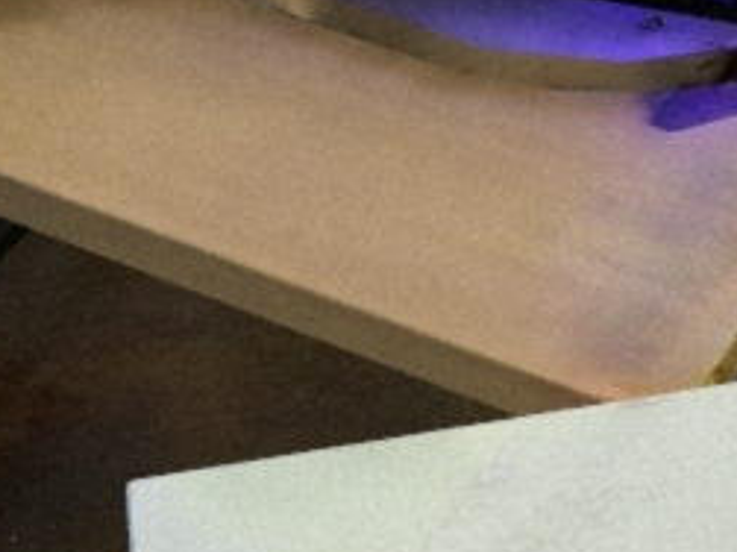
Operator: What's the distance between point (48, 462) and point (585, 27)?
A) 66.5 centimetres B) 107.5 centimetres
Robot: B
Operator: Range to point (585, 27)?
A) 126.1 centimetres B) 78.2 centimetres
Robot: B
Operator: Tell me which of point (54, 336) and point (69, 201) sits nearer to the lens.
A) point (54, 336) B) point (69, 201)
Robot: B
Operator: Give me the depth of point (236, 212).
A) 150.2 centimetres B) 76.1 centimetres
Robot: B
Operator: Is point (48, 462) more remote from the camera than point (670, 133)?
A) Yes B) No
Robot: A
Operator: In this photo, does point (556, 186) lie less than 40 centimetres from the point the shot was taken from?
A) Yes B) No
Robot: B
